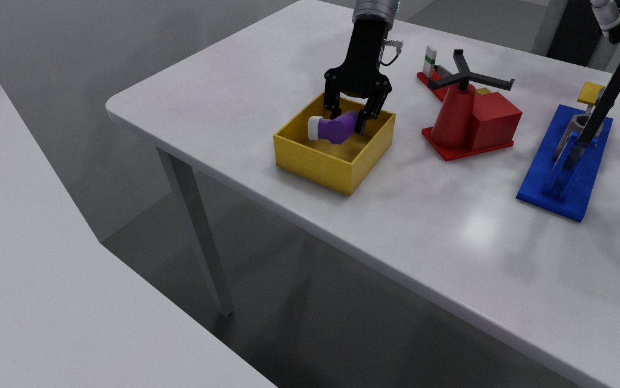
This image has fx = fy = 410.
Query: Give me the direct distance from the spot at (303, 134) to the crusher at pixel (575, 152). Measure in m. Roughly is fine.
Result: 0.36m
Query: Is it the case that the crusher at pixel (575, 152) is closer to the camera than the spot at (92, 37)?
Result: Yes
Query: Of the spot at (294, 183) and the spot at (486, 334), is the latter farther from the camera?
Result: Yes
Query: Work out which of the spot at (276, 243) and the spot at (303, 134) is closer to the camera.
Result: The spot at (303, 134)
